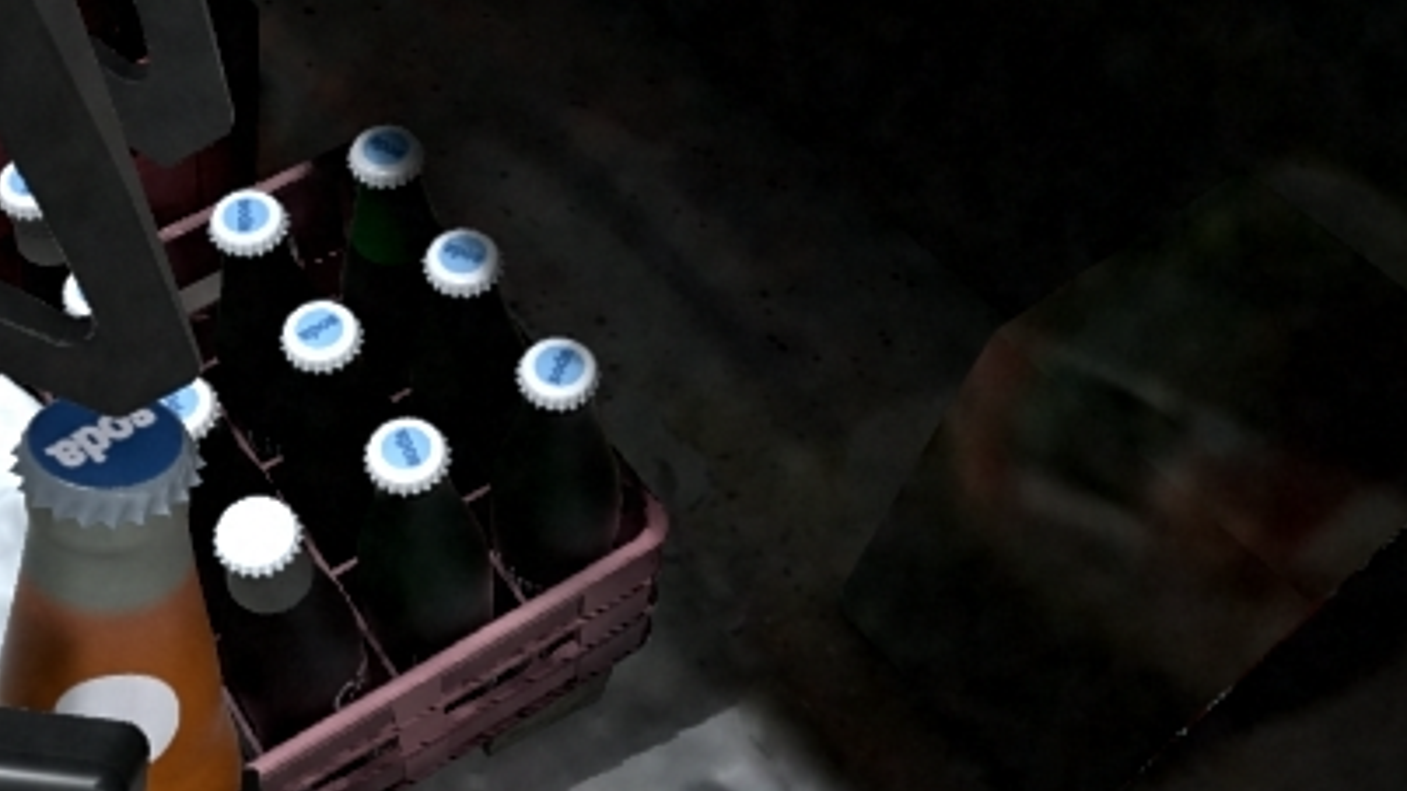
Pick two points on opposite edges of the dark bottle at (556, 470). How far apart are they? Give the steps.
Actual span ≈ 4.9 cm
Edges: (494, 470), (619, 470)
Span in the image = 619 − 494 = 125 px
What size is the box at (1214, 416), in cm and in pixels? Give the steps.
Actual span ≈ 29.0 cm
Edges: (920, 689), (1377, 266)
Span in the image = √((1377 − 920)² + (689 − 266)²) = 623 px
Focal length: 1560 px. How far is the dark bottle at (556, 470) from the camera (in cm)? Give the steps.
Distance from the camera = focal length × actual span / span in the image = 1560 × 4.9 / 125 = 61.2 cm
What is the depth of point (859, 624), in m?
0.839
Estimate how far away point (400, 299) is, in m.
0.663
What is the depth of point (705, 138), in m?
1.049
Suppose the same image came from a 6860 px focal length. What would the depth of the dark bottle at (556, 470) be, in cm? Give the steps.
Distance from the camera = focal length × actual span / span in the image = 6860 × 4.9 / 125 = 268.9 cm
